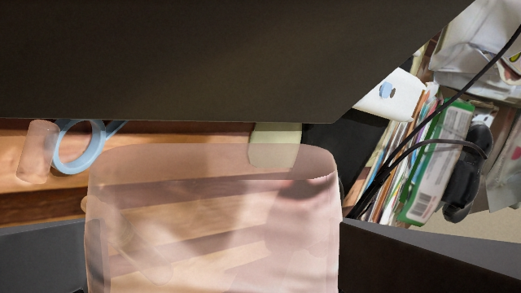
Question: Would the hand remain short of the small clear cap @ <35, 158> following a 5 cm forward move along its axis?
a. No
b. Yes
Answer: b

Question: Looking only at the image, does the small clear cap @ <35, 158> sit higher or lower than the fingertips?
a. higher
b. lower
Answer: a

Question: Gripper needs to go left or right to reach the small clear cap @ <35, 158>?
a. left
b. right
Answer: a

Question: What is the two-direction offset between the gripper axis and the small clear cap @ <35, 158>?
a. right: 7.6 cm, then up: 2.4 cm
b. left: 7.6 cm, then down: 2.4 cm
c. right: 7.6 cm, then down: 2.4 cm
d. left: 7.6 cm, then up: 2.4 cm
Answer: b

